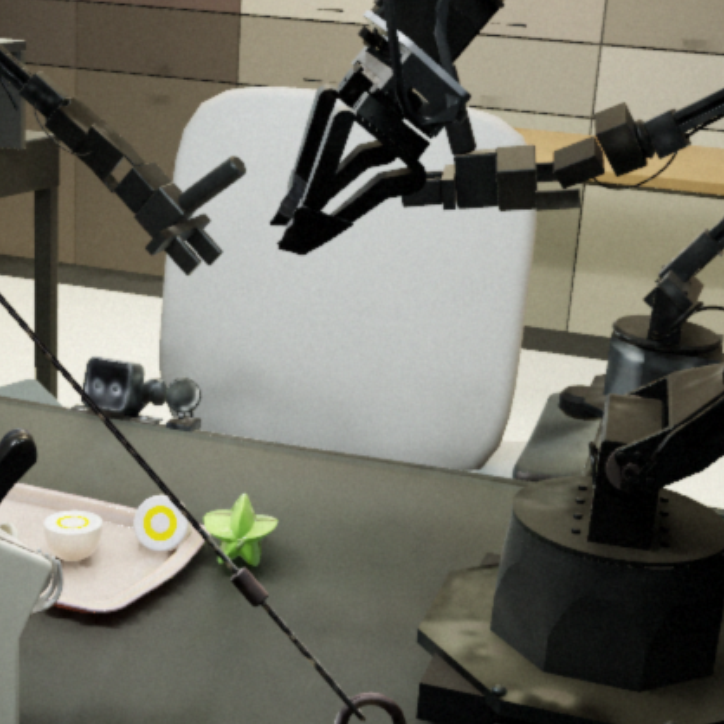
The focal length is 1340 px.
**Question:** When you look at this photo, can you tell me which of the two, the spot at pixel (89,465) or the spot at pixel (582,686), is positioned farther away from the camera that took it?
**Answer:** The spot at pixel (89,465).

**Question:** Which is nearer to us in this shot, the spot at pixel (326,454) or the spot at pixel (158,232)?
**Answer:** The spot at pixel (326,454).

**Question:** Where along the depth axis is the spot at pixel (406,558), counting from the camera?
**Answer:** 0.948 meters.

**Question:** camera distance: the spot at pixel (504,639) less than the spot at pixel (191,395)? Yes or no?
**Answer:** Yes.

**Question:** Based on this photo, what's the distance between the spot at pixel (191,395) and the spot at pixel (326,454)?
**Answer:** 0.140 meters.

